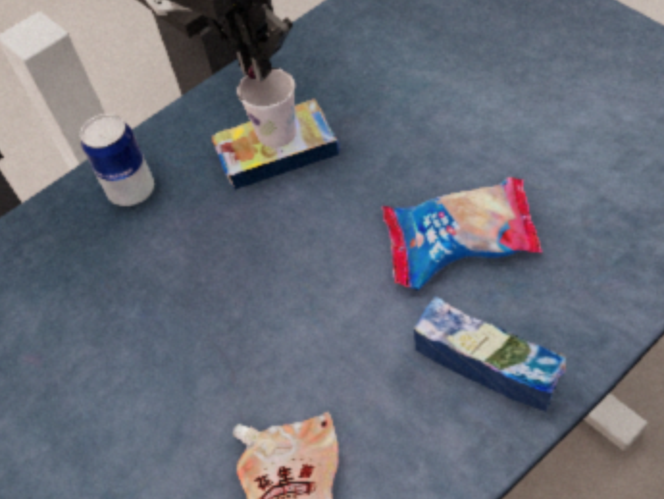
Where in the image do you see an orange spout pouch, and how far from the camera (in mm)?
(287, 488), 881 mm

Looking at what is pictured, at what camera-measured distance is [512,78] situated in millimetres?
1240

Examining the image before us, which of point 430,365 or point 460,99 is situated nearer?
point 430,365

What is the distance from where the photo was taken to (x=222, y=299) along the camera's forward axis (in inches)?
41.90

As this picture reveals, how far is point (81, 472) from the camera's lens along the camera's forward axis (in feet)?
3.103

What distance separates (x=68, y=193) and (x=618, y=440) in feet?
3.594

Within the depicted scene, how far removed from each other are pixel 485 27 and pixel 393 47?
0.474ft

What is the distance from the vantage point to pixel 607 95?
3.934 feet

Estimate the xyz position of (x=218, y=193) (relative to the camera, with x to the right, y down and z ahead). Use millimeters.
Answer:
(-149, -72, 1170)

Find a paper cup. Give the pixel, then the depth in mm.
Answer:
[256,97], 1162 mm

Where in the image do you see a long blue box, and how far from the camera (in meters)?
(505,372), 0.893 meters

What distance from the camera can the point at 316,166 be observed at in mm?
1179

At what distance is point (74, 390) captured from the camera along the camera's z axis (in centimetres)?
101.1

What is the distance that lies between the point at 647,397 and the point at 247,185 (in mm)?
991

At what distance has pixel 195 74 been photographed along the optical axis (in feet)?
4.881

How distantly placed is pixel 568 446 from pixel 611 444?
0.085 meters

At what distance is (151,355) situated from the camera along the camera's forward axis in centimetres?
102.7

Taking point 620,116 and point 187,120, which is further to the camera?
point 187,120

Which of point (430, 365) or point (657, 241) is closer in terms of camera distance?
point (430, 365)

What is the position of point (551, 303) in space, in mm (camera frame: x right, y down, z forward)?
(266, 65, 1004)
